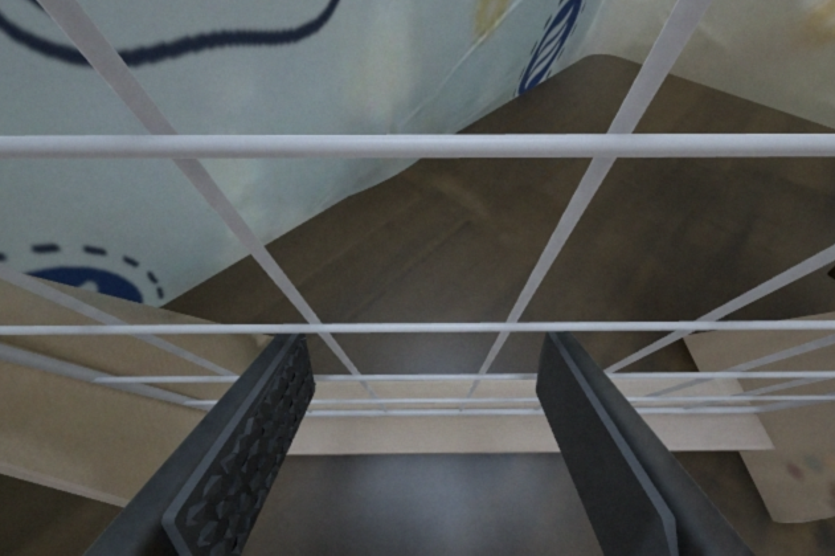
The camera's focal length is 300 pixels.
- need to line the fingers up with point (721, 421), which way, left or right? Answer in a sentence.
- Point (721, 421) is positioned to the gripper's right.
- Left of the end effector or right of it, where's point (784, 503)? Answer in a sentence.
- To reach point (784, 503), the hand has to go right.
- Where's point (766, 497) relative to the claw, left or right? Answer in a sentence.
- To center on point (766, 497), the arm must translate right.
- Tool frame: point (721, 421)'s up/down offset from the tool axis? Answer in a sentence.
- In the gripper frame, the vertical correction needed to align with point (721, 421) is 0.106 m down.
- How far does the TCP still need to travel forward to reach the level of point (766, 497)? Answer in a sentence.
- In the gripper's forward direction, the gap from the tips to point (766, 497) measures 0.044 m.
- Along the approach axis only, how far from the fingertips to point (784, 503)? Answer in a sentence.
- The along-axis distance from the fingertips to point (784, 503) works out to 0.036 m.
- Would moving the gripper 0.09 m in its pointing direction leave it still before point (721, 421)? Return a boolean.
- false
